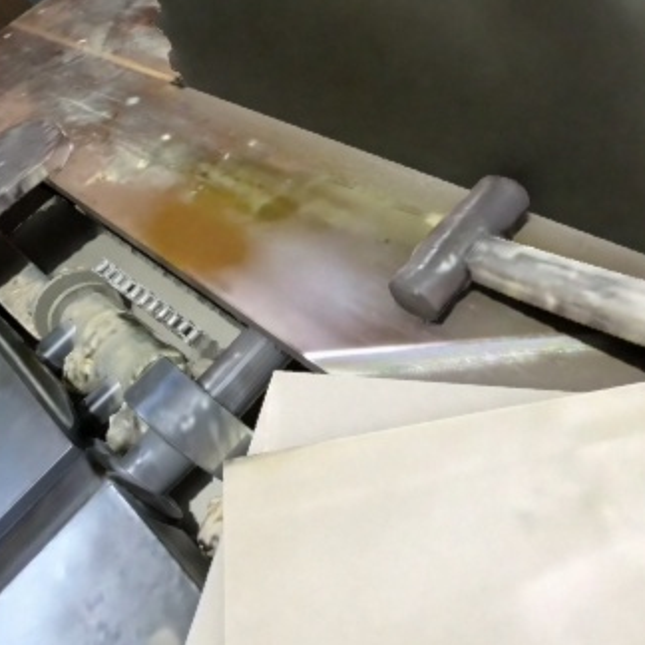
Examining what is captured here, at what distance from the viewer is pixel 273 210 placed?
0.394 metres

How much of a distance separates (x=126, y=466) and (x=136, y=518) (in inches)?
2.53

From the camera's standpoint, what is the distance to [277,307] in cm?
34.2

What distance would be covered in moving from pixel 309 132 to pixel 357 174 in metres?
0.073

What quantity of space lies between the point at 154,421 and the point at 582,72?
29.5cm

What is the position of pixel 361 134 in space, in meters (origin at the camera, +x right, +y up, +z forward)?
(0.029, 0.133, 0.386)

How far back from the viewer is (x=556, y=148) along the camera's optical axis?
27.1cm

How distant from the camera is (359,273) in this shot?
33.5 cm

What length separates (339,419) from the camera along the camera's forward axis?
269 millimetres

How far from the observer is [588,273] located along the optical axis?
242 mm

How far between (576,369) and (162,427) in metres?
0.239

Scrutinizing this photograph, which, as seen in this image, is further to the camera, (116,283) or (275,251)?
(116,283)

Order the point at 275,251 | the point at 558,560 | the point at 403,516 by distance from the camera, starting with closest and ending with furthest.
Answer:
the point at 558,560 → the point at 403,516 → the point at 275,251

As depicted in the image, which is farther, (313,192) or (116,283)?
(116,283)

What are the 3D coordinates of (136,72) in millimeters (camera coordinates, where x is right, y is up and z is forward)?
(-192, 260, 585)

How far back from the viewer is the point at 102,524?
0.308 metres

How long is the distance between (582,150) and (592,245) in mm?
57

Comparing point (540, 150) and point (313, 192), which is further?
point (313, 192)

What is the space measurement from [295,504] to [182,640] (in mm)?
96

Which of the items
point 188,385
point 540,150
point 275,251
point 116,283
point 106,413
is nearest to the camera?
point 540,150

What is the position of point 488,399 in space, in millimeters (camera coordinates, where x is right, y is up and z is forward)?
(79, -36, 249)

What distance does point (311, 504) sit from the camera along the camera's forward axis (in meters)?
0.229

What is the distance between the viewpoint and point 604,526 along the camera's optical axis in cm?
18.9
